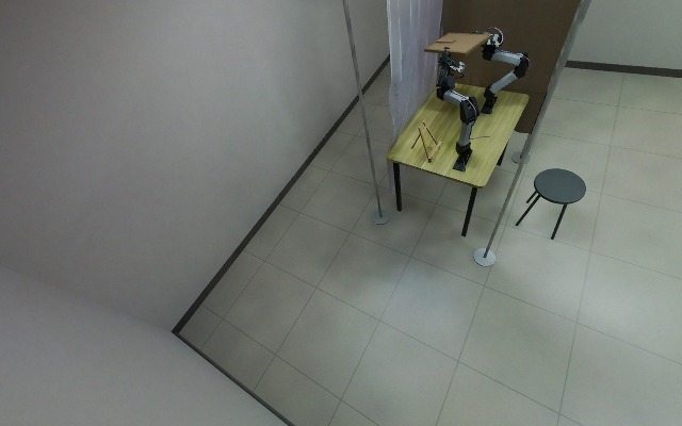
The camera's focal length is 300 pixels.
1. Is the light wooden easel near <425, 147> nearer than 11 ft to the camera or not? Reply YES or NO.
YES.
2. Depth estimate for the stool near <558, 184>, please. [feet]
~7.2 ft.
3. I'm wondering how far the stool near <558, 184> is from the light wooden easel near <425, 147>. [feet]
~3.3 ft.
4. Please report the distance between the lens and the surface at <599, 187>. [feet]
~8.5 ft.
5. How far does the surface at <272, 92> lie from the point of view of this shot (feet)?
~8.8 ft.
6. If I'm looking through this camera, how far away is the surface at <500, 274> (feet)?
~7.7 ft.
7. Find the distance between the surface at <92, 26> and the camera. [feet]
~5.0 ft.
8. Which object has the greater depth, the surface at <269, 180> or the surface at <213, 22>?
The surface at <269, 180>.
